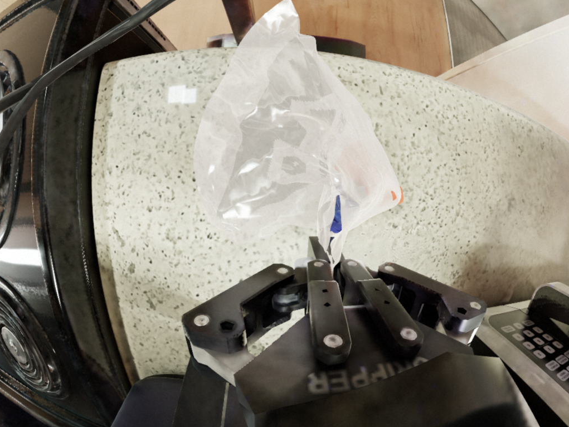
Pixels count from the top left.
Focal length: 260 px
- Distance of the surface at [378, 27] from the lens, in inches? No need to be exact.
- 38 in.
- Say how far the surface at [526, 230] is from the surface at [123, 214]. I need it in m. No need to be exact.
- 0.45 m.
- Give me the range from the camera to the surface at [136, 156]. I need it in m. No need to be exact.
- 0.20 m.
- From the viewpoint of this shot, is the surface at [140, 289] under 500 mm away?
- Yes.
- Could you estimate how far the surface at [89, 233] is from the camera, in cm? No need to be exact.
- 20 cm.
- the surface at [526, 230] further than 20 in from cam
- No.
